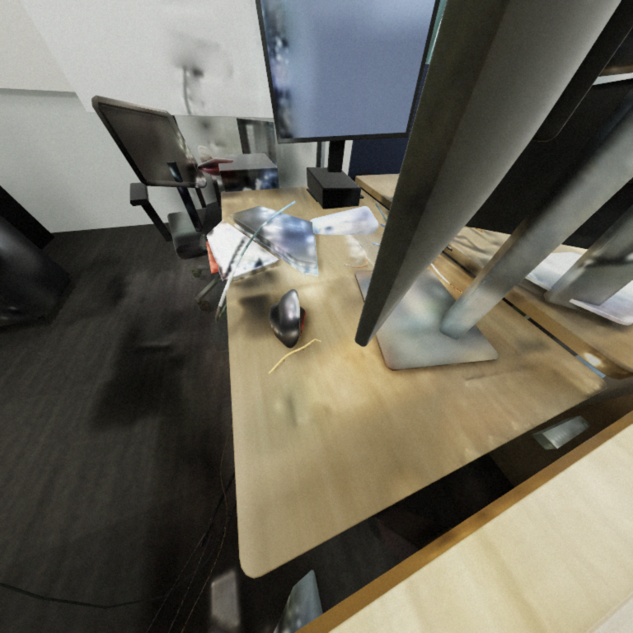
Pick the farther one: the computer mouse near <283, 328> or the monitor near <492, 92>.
the computer mouse

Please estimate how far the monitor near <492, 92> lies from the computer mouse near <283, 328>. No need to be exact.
29 cm

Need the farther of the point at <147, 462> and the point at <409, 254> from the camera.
the point at <147, 462>

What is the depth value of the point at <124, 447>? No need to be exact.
80 cm

